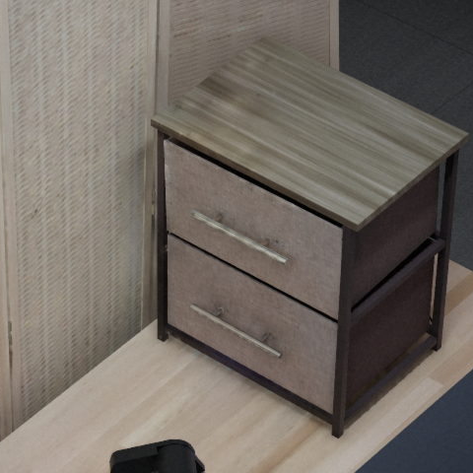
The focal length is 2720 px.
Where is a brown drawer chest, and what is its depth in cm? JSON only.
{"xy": [316, 157], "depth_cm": 438.4}
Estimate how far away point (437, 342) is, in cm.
472.8
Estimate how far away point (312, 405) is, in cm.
457.7
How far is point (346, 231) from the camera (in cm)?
428.1
